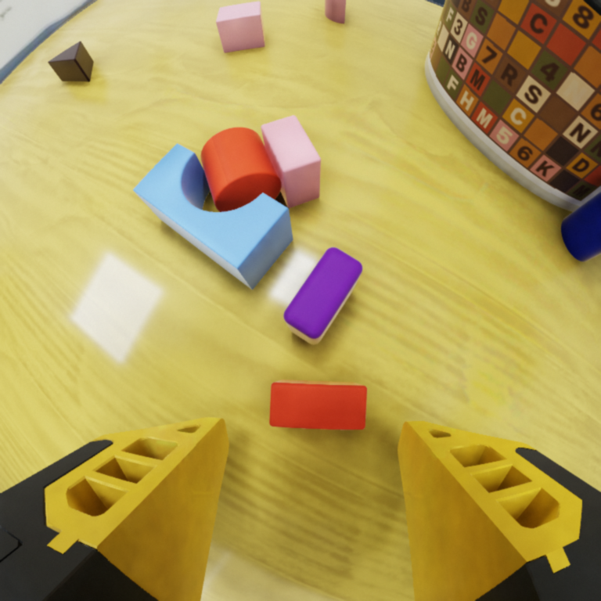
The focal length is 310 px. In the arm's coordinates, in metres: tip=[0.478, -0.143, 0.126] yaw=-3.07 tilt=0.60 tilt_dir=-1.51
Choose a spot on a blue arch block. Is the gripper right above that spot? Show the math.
Blue arch block: at (256, 239)
Where the gripper would land: (312, 420)
Error right in the picture: about -0.020 m
Error up in the picture: about 0.063 m
Picture right, in the arm's axes = (cos(yaw), sin(yaw)) = (cos(-3.07), sin(-3.07)) = (-0.997, -0.072)
Picture up, in the arm's axes = (-sin(yaw), cos(yaw)) = (0.072, -0.997)
Move = error right * picture right + error up * picture up = -0.020 * (-0.997, -0.072) + 0.063 * (0.072, -0.997) = (0.024, -0.061) m
Goal = tip + move = (0.478, -0.143) + (0.024, -0.061) = (0.502, -0.204) m
Distance to move = sqrt(0.024^2 + (-0.061)^2) = 0.066 m
Lined up (within 0.02 m)? 0.066 >= 0.02, so no
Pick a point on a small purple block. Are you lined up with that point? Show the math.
Small purple block: at (320, 289)
Where the gripper would land: (312, 420)
Error right in the picture: about 0.002 m
Error up in the picture: about 0.045 m
Picture right, in the arm's axes = (cos(yaw), sin(yaw)) = (cos(-3.07), sin(-3.07)) = (-0.997, -0.072)
Picture up, in the arm's axes = (-sin(yaw), cos(yaw)) = (0.072, -0.997)
Move = error right * picture right + error up * picture up = 0.002 * (-0.997, -0.072) + 0.045 * (0.072, -0.997) = (0.001, -0.045) m
Goal = tip + move = (0.478, -0.143) + (0.001, -0.045) = (0.479, -0.188) m
Distance to move = sqrt(0.001^2 + (-0.045)^2) = 0.045 m
Lined up (within 0.02 m)? 0.045 >= 0.02, so no
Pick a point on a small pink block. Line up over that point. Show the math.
Small pink block: at (290, 136)
Where the gripper would land: (312, 420)
Error right in the picture: about -0.009 m
Error up in the picture: about 0.108 m
Picture right, in the arm's axes = (cos(yaw), sin(yaw)) = (cos(-3.07), sin(-3.07)) = (-0.997, -0.072)
Picture up, in the arm's axes = (-sin(yaw), cos(yaw)) = (0.072, -0.997)
Move = error right * picture right + error up * picture up = -0.009 * (-0.997, -0.072) + 0.108 * (0.072, -0.997) = (0.017, -0.107) m
Goal = tip + move = (0.478, -0.143) + (0.017, -0.107) = (0.495, -0.250) m
Distance to move = sqrt(0.017^2 + (-0.107)^2) = 0.108 m
Lined up before moving (within 0.02 m)? 0.108 >= 0.02, so no
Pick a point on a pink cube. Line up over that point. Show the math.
Pink cube: at (238, 23)
Where the gripper would land: (312, 420)
Error right in the picture: about -0.049 m
Error up in the picture: about 0.228 m
Picture right, in the arm's axes = (cos(yaw), sin(yaw)) = (cos(-3.07), sin(-3.07)) = (-0.997, -0.072)
Picture up, in the arm's axes = (-sin(yaw), cos(yaw)) = (0.072, -0.997)
Move = error right * picture right + error up * picture up = -0.049 * (-0.997, -0.072) + 0.228 * (0.072, -0.997) = (0.065, -0.224) m
Goal = tip + move = (0.478, -0.143) + (0.065, -0.224) = (0.543, -0.367) m
Distance to move = sqrt(0.065^2 + (-0.224)^2) = 0.233 m
Lined up before moving (within 0.02 m)? 0.233 >= 0.02, so no
